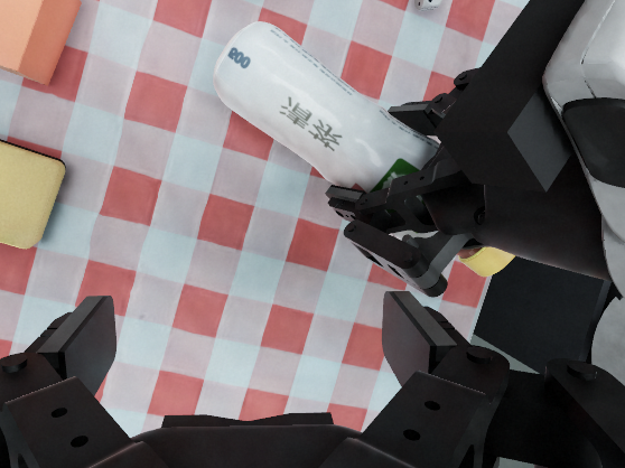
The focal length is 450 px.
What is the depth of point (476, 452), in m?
0.078
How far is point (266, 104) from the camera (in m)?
0.281
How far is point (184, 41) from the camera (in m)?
0.366
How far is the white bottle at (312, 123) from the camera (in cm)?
28.3
